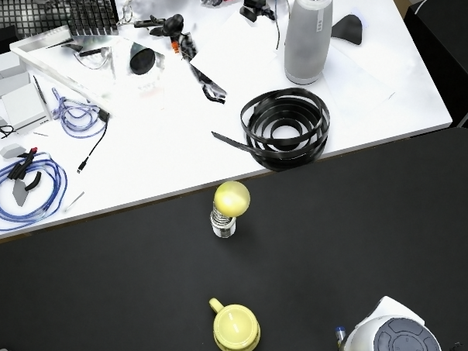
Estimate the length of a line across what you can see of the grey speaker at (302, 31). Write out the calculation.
Real size ≈ 10.2 cm
Edge pixels: (286, 29), (330, 35)
Size in the image = √((330 − 286)² + (35 − 29)²) = 44 px
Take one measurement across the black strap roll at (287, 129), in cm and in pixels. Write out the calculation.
Real size ≈ 22.3 cm
Edge pixels: (246, 104), (323, 151)
Size in the image = √((323 − 246)² + (151 − 104)²) = 90 px
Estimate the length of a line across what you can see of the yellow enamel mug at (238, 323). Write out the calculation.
Real size ≈ 8.6 cm
Edge pixels: (213, 328), (257, 321)
Size in the image = √((257 − 213)² + (328 − 321)²) = 45 px
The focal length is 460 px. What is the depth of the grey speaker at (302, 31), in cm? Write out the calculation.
Distance from the camera = focal length × real size ÷ size in the image = 460 × 10.2 ÷ 44 = 106.6 cm
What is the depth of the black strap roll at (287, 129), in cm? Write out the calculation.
Distance from the camera = focal length × real size ÷ size in the image = 460 × 22.3 ÷ 90 = 114.0 cm
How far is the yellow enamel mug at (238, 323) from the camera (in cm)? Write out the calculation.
Distance from the camera = focal length × real size ÷ size in the image = 460 × 8.6 ÷ 45 = 87.9 cm
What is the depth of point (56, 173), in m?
1.183
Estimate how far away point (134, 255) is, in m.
1.058
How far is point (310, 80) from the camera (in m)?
1.189
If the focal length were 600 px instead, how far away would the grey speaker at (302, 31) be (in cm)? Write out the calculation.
Distance from the camera = focal length × real size ÷ size in the image = 600 × 10.2 ÷ 44 = 139.1 cm
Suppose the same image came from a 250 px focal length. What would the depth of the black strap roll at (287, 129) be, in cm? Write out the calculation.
Distance from the camera = focal length × real size ÷ size in the image = 250 × 22.3 ÷ 90 = 61.9 cm
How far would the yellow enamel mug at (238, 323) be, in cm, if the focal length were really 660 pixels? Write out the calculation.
Distance from the camera = focal length × real size ÷ size in the image = 660 × 8.6 ÷ 45 = 126.1 cm
